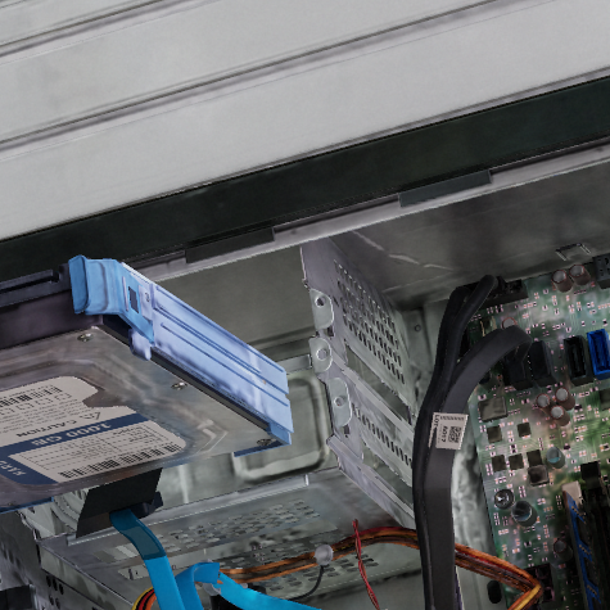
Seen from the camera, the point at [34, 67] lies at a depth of 1.54 m.
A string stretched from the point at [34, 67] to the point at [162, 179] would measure 0.08 m.
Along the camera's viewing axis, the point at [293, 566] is 1.37 m out.
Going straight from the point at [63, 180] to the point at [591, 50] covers 0.21 m.
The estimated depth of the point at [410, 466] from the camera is 1.44 m.
